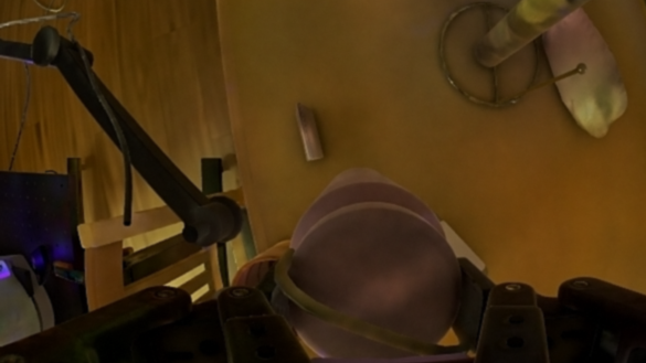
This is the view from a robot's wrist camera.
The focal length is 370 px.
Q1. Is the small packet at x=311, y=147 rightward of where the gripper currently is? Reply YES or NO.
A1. NO

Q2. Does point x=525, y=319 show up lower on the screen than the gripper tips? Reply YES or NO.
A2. YES

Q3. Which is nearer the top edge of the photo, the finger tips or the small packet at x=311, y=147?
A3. the small packet at x=311, y=147

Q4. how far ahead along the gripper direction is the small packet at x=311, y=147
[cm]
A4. 30

